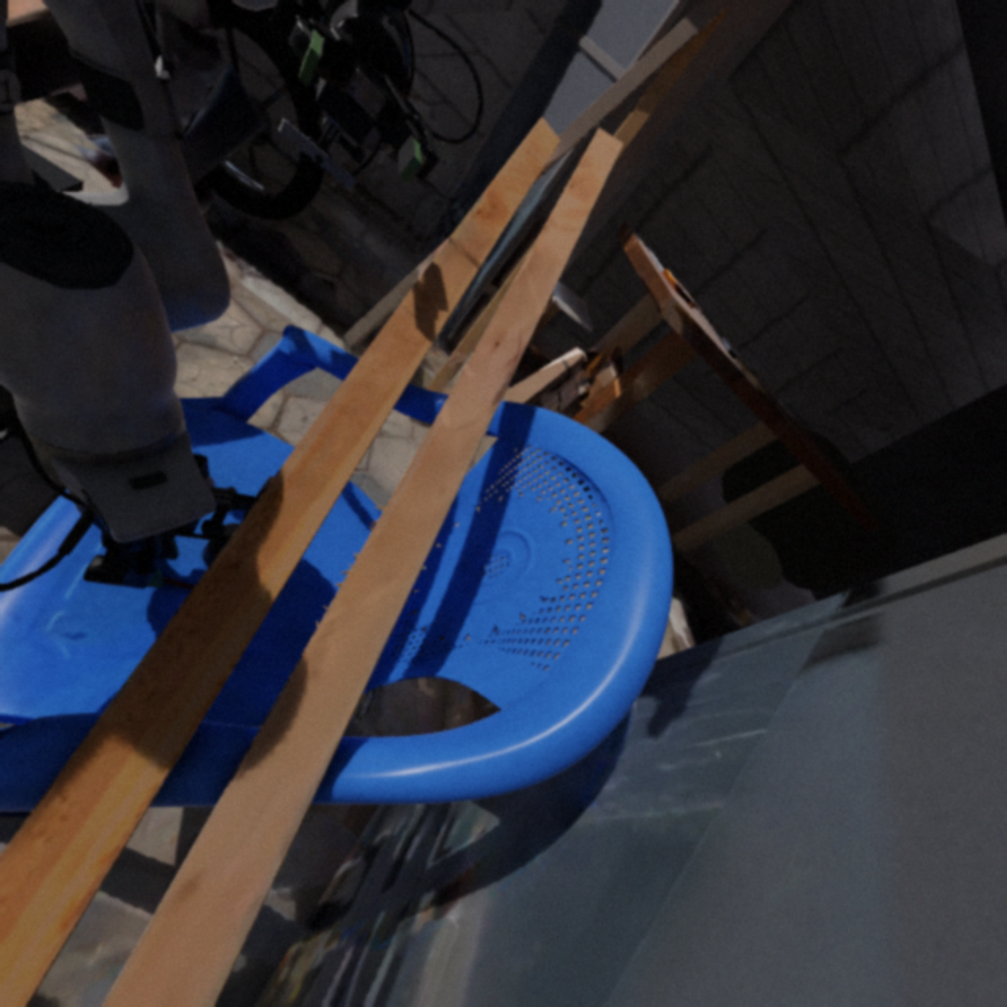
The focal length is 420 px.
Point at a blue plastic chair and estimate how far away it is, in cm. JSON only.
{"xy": [590, 672], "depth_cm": 37.7}
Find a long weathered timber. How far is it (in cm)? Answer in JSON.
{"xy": [611, 101], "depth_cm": 130.9}
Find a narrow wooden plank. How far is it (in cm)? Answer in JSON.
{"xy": [63, 820], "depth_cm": 22.6}
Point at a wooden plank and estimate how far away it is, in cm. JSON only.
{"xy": [266, 787], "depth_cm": 28.0}
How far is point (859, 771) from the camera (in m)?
0.309
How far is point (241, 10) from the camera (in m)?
1.234
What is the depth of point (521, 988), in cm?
36.2
